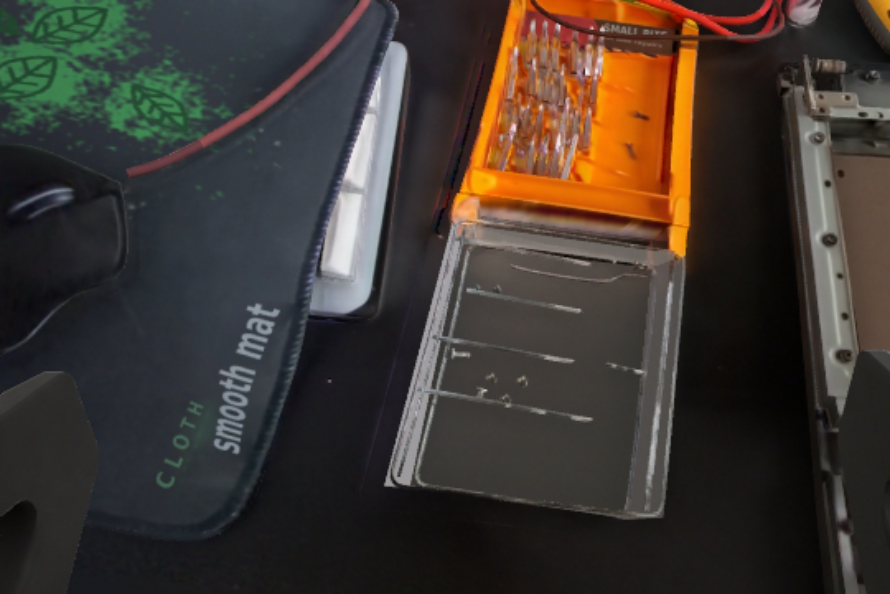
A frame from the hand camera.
Between point column 5, row 117 and point column 55, row 314, which lies closer to the gripper fingers? Answer in a sentence.
Answer:
I'd say point column 55, row 314.
Along the approach direction, how far must the gripper still advance to reach the orange screw bit box at column 595, row 136? Tell me briefly.
Answer:
Roughly 296 mm.
How far across, left or right, is the orange screw bit box at column 595, row 136 from the jaws? Answer in a sentence.
Answer:
It's 37 mm right.
